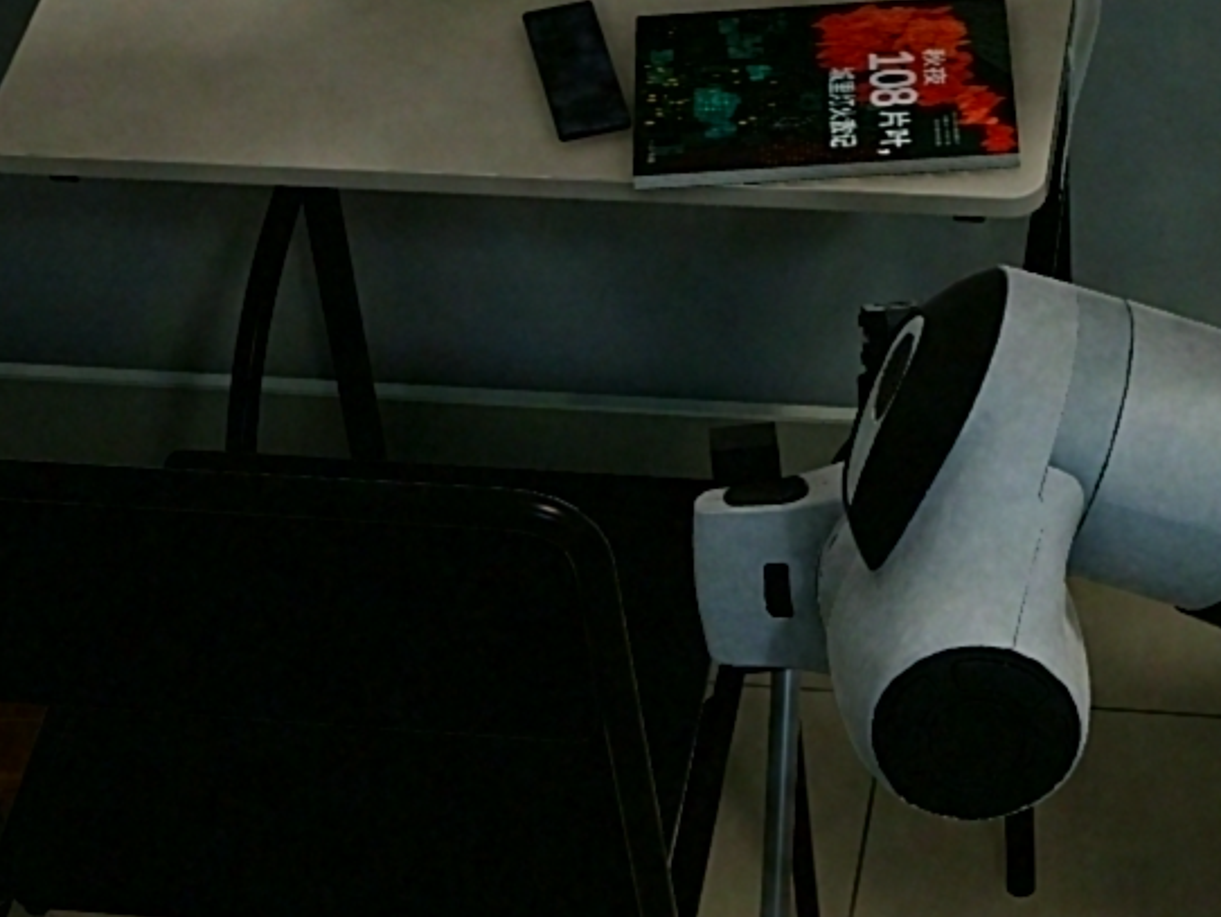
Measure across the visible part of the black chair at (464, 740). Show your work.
Actual size ≈ 45.1 cm
Opposite edges: (34, 740), (801, 740)
Size in pixels = 801 - 34 = 767 px
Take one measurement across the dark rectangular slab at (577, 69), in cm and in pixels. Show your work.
Actual size ≈ 4.2 cm
Opposite edges: (541, 81), (610, 60)
Size in pixels = √((610 - 541)² + (81 - 60)²) = 72 px
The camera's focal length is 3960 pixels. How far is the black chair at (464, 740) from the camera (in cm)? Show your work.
Distance from the camera = focal length × actual size / size in pixels = 3960 × 45.1 / 767 = 232.9 cm
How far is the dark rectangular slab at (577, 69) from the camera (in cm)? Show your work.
Distance from the camera = focal length × actual size / size in pixels = 3960 × 4.2 / 72 = 231.0 cm
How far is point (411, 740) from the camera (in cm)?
221.9
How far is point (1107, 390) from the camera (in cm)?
131.1
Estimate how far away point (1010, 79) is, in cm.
219.8
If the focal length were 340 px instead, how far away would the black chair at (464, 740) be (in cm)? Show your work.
Distance from the camera = focal length × actual size / size in pixels = 340 × 45.1 / 767 = 20.0 cm
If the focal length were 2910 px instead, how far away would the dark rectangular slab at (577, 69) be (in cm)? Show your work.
Distance from the camera = focal length × actual size / size in pixels = 2910 × 4.2 / 72 = 169.8 cm
